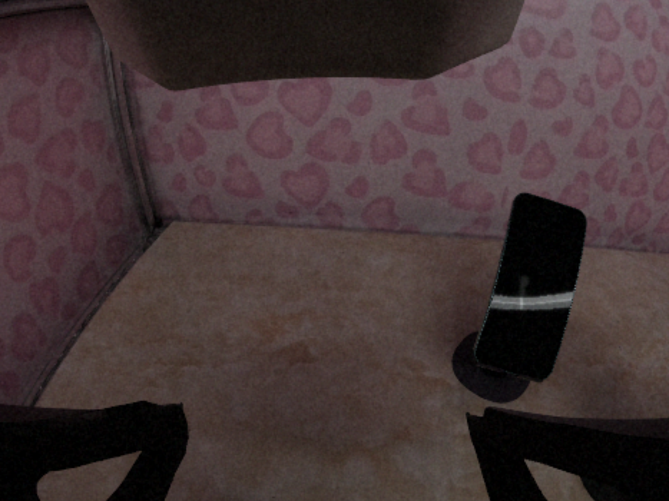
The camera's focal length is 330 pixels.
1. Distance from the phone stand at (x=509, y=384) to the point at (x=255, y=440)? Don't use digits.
Nine inches.
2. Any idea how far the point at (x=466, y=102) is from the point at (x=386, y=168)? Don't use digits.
Six inches.
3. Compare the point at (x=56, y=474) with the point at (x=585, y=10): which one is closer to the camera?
The point at (x=56, y=474).
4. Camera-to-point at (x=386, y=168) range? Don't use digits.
Eighteen inches.
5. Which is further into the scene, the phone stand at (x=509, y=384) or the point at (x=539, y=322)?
The phone stand at (x=509, y=384).
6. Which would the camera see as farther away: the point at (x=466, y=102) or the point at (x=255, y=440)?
The point at (x=466, y=102).
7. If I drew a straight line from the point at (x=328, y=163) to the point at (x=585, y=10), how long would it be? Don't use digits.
Eighteen inches.
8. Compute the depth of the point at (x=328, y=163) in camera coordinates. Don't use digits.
Eighteen inches.
